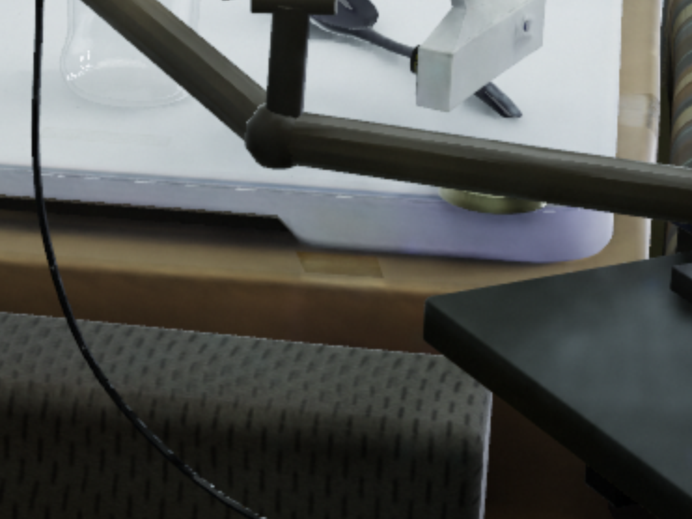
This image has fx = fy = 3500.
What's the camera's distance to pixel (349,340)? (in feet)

roughly 6.6 feet

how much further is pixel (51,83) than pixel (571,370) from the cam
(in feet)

roughly 1.7 feet

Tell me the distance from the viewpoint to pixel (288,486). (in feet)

roughly 6.1 feet

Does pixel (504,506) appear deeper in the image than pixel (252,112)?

yes

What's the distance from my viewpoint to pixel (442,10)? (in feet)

roughly 7.6 feet

